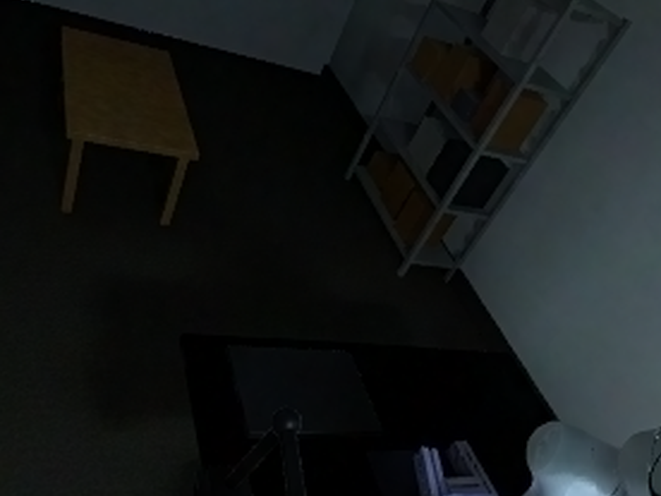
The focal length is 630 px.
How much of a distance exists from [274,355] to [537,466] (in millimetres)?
681

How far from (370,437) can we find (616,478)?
58.6 centimetres

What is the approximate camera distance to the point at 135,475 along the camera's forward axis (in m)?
1.92

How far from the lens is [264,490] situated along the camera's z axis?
4.045ft

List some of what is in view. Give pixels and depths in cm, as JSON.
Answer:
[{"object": "dark rectangular panel", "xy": [259, 389], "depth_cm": 140.6}]

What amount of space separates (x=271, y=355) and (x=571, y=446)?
0.72 meters

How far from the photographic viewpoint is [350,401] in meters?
1.50

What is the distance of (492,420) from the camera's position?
168.6 centimetres

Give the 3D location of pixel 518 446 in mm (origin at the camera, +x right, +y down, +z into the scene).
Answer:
(487, 525, 1646)

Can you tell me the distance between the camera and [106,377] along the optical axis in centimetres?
216.3

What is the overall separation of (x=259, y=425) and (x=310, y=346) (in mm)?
335

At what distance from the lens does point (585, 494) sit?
1014mm

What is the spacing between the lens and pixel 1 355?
6.742ft

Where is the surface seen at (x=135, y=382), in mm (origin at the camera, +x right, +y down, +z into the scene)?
(-704, 489, 2198)

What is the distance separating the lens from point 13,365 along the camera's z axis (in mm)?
2045
